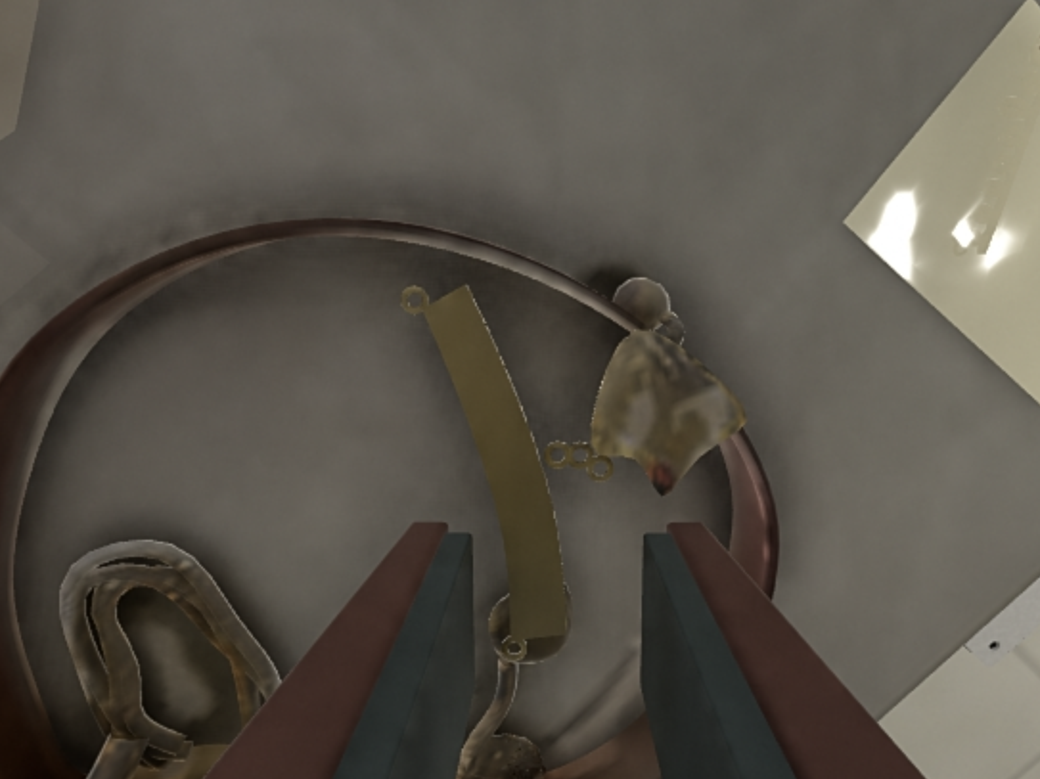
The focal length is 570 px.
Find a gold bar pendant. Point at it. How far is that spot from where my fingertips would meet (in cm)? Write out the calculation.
Where the fingertips would meet: at (557, 617), depth ≈ 6.6 cm
Gold bar pendant: at (472, 360), depth ≈ 6.3 cm
Forward = object depth − fingertip depth = 6.3 − 6.6 = -0.3 cm
Right of the fingertips ≈ -1.0 cm
Down from the fingertips ≈ -2.9 cm
Total distance = √(forward² + right² + down²) = √((-0.3)² + (-1.0)² + (-2.9)²) = 3.1 cm
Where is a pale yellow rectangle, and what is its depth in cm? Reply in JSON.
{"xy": [1008, 177], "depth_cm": 8.7}
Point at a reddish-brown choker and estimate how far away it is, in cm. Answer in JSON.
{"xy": [0, 716], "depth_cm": 8.4}
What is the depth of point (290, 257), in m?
0.080
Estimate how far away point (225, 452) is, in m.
0.086
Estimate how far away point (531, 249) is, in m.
0.084
